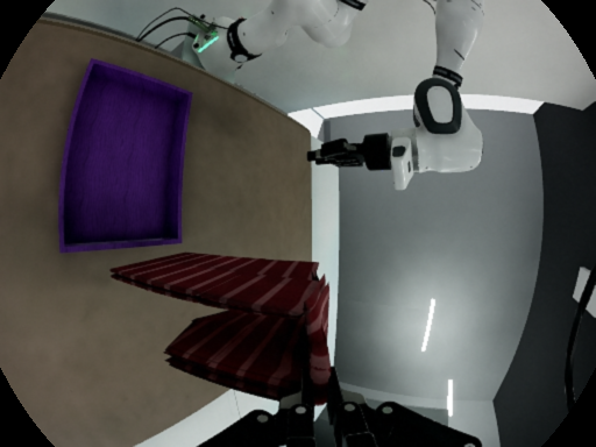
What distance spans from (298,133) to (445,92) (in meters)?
0.570

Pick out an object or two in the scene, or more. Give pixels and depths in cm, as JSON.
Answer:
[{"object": "box", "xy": [141, 118], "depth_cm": 30.4}]

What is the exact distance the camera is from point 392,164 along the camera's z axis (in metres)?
0.337

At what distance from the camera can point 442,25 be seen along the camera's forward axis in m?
0.263

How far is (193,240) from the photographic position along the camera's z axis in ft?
1.406

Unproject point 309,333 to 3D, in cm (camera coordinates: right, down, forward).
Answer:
(0.7, 6.7, 12.8)

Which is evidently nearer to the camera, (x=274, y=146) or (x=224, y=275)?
(x=224, y=275)

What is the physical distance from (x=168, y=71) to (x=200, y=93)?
9.5cm

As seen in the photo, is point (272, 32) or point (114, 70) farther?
point (272, 32)

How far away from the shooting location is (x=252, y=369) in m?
0.153

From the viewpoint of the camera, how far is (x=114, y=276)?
0.194 meters

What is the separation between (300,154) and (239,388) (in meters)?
0.765

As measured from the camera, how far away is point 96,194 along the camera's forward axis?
25.0cm

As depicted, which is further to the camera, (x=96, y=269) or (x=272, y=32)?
(x=272, y=32)

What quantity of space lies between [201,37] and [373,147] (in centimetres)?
57.3

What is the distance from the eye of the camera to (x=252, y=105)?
56.5 centimetres

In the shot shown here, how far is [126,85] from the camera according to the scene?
0.264 m

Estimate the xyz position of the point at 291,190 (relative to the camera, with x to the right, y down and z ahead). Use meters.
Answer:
(-0.021, -0.110, 0.753)
